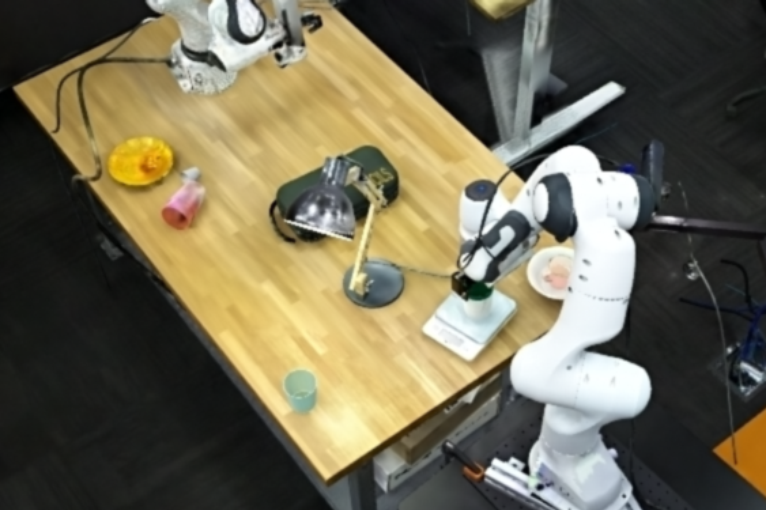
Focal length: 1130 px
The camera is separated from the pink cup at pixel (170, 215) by 9 feet.
